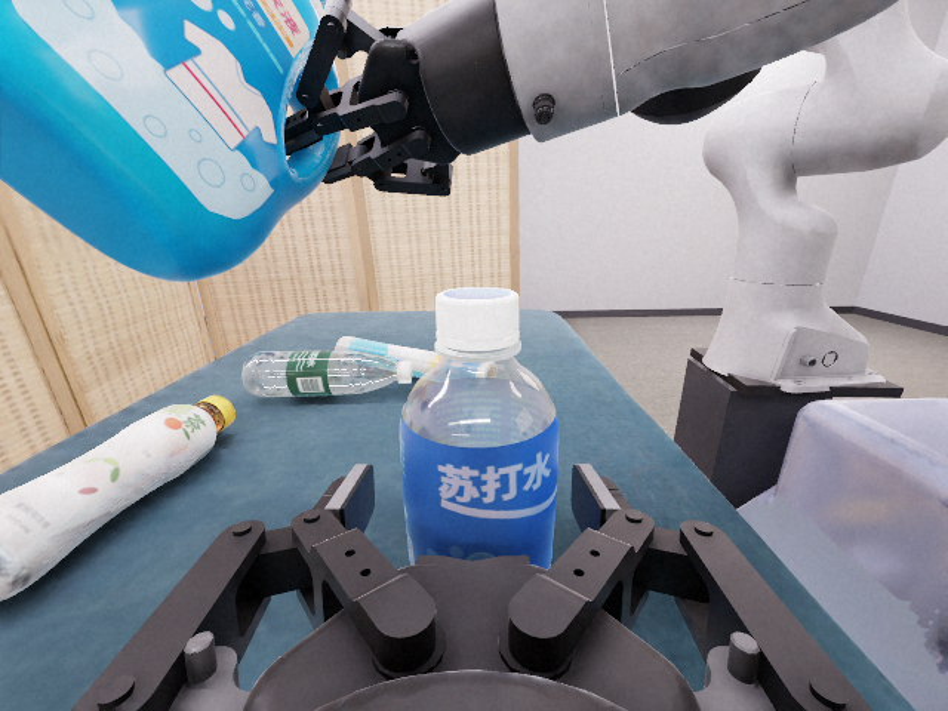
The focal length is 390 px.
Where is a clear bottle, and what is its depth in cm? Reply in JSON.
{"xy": [294, 378], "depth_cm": 51.9}
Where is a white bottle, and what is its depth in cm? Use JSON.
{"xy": [62, 516], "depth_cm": 27.3}
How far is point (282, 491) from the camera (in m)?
0.360
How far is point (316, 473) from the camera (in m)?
0.385
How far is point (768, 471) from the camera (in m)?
0.595
